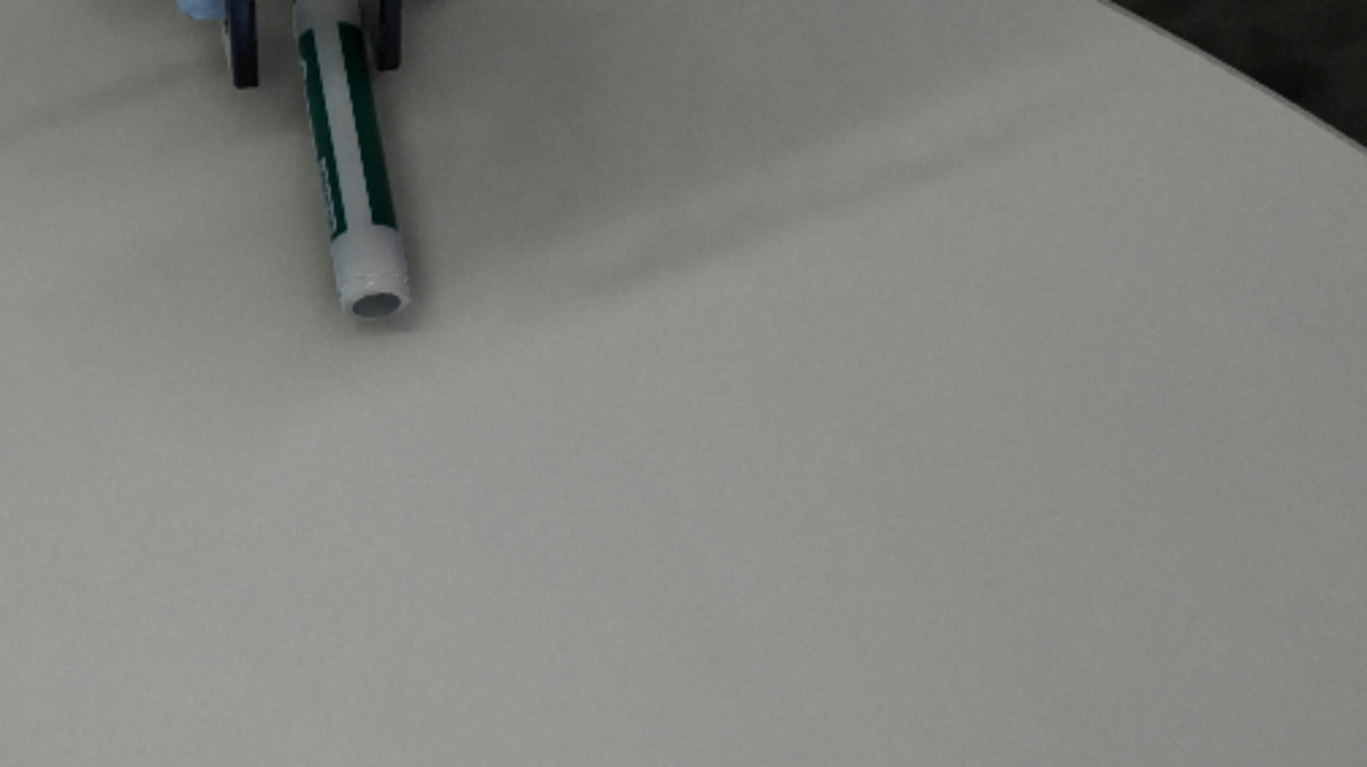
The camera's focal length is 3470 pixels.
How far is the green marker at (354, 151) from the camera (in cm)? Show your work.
Real size ≈ 1.8 cm
Opposite edges: (314, 159), (384, 147)
Size in pixels = sqrt((384 - 314)^2 + (159 - 147)^2) = 71 px
Depth = focal length * real size / size in pixels = 3470 * 1.8 / 71 = 88.0 cm
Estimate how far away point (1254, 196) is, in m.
0.910
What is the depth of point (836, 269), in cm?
89.5
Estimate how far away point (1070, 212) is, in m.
0.906
